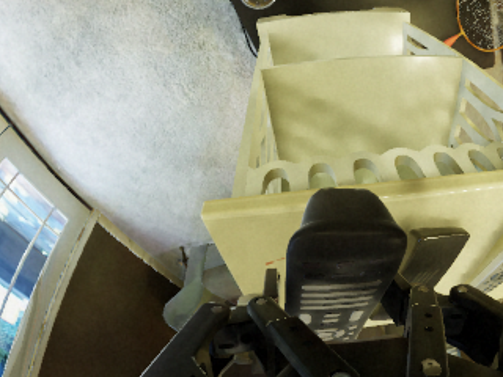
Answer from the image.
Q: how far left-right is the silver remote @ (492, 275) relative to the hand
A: 18.8 centimeters right
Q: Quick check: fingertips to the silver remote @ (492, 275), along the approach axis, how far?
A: 5.8 centimeters
